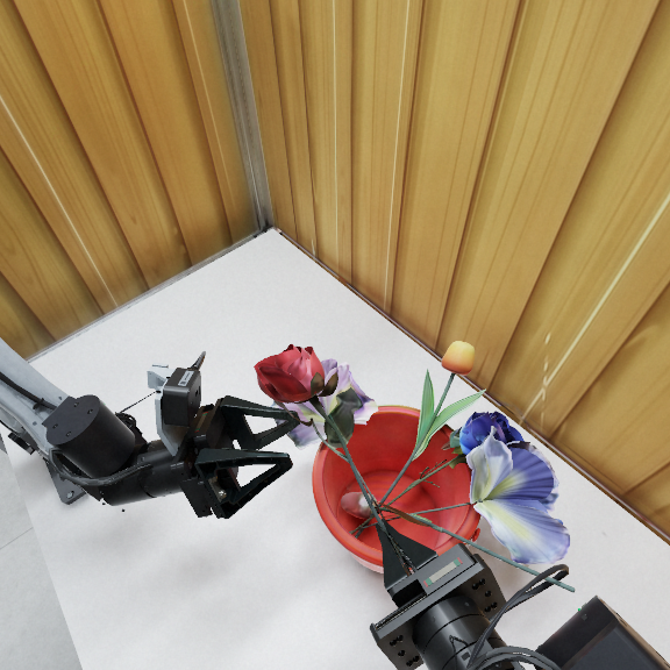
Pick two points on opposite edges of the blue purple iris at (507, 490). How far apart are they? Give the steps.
True size ≈ 10.8 cm
Edges: (490, 529), (530, 443)
Size in the image = √((530 - 490)² + (529 - 443)²) = 95 px
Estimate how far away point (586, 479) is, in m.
0.675
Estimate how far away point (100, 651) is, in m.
0.608
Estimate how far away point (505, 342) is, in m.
0.691
